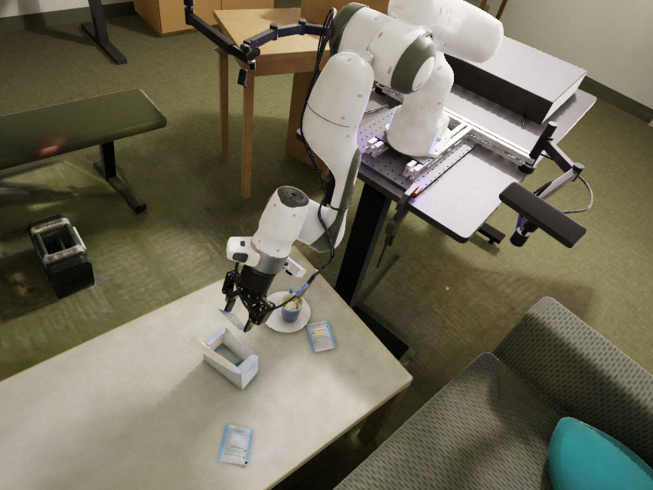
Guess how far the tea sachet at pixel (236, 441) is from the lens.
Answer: 1.0 m.
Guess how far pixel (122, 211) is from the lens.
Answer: 2.1 m.
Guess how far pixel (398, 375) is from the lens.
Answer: 1.2 m.
